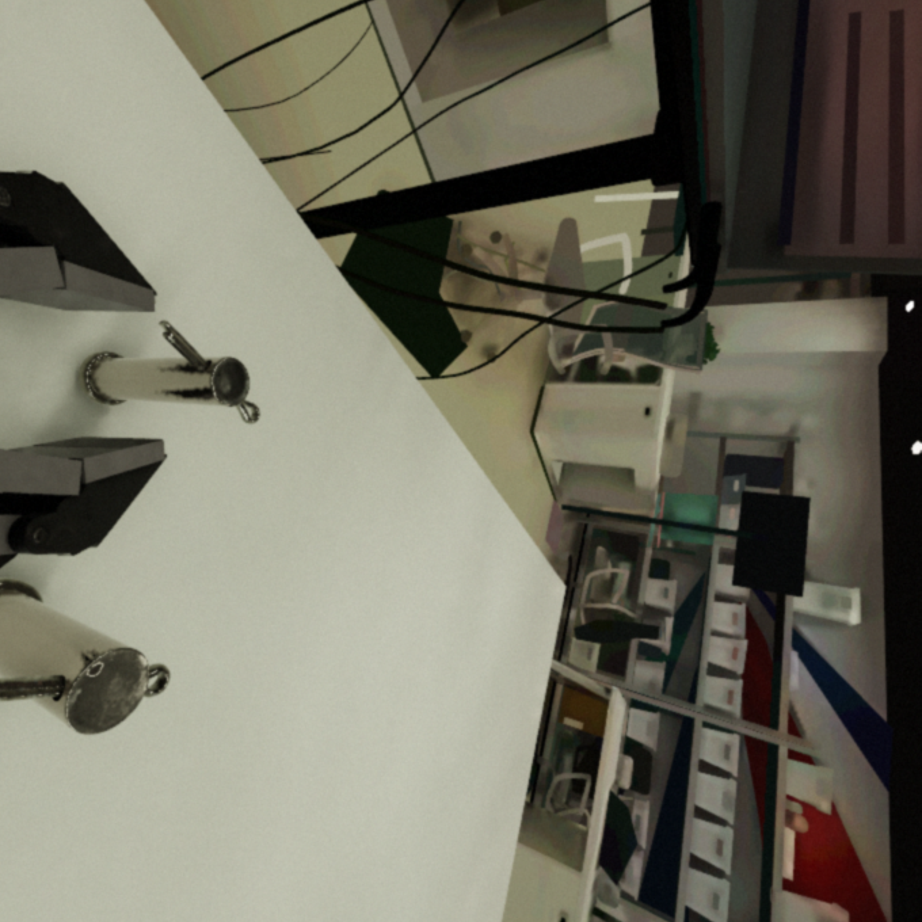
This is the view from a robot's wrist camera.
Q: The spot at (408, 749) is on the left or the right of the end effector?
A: Right.
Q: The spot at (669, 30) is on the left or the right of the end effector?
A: Right.
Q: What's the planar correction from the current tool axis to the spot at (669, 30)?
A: 18 cm to the right, 13 cm up.
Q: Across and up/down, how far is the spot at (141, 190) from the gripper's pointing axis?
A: 1 cm to the left, 6 cm up.
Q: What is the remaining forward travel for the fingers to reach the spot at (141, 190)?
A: ~4 cm.
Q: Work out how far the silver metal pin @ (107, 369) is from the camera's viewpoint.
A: ~16 cm.
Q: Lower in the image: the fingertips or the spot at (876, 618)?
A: The spot at (876, 618).
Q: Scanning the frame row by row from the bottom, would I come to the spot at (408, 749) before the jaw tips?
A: Yes.
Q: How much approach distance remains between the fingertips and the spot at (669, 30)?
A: ~7 cm.
